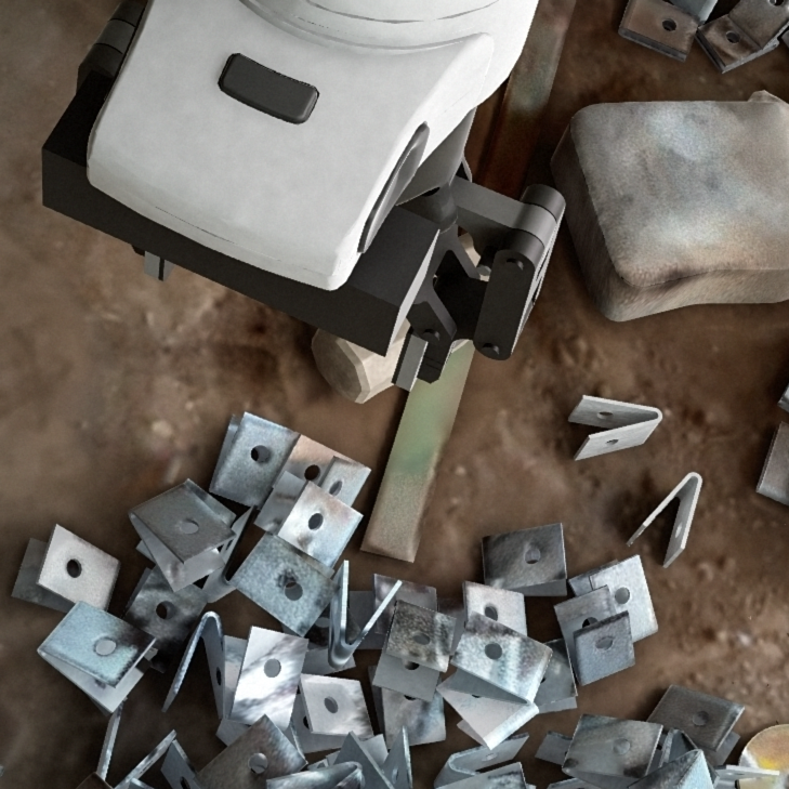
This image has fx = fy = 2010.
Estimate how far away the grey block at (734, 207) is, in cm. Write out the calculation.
Actual span: about 11.0 cm
Opposite edges: (722, 101), (746, 302)
Apparent span = sqrt((746 - 722)^2 + (302 - 101)^2) = 202 px
Distance = focal length * actual span / apparent span = 2010 * 11.0 / 202 = 109.5 cm
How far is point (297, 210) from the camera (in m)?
0.441
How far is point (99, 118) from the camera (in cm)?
44.1
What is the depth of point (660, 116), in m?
1.080
